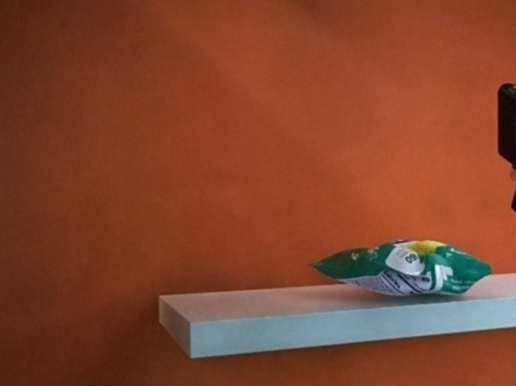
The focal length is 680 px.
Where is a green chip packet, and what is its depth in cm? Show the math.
Position in the image: (463, 271)
Endpoints: (312, 267), (491, 267)
Apparent size = 491 - 312 = 179 px
Physical size ~ 17.5 cm
Depth = focal length * physical size / apparent size = 680 * 17.5 / 179 = 66.5 cm
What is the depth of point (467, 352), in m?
0.830
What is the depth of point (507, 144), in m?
0.497
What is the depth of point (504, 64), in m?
0.845
